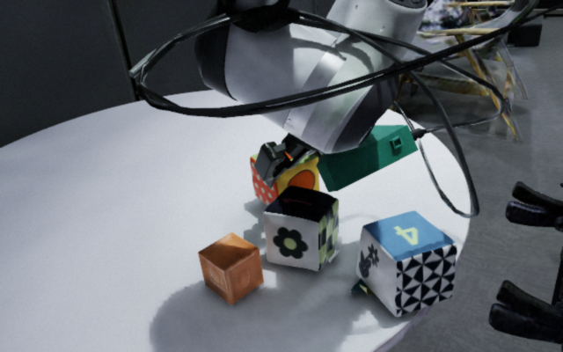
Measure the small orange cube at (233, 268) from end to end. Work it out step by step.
Real size: about 7.4 cm
Edges: (216, 241), (248, 293)
Size in pixels = sqrt((248 - 216)^2 + (293 - 241)^2) = 61 px
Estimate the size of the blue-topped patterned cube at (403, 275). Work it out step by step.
Real size: about 12.3 cm
Edges: (396, 316), (416, 211)
Size in pixels = sqrt((416 - 396)^2 + (316 - 211)^2) = 107 px
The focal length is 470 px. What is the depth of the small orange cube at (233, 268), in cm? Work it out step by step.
Depth = focal length * real size / size in pixels = 470 * 7.4 / 61 = 57.0 cm
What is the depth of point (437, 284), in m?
0.512
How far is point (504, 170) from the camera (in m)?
2.229
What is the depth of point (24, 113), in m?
1.185
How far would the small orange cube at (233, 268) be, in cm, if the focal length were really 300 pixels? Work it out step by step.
Depth = focal length * real size / size in pixels = 300 * 7.4 / 61 = 36.4 cm
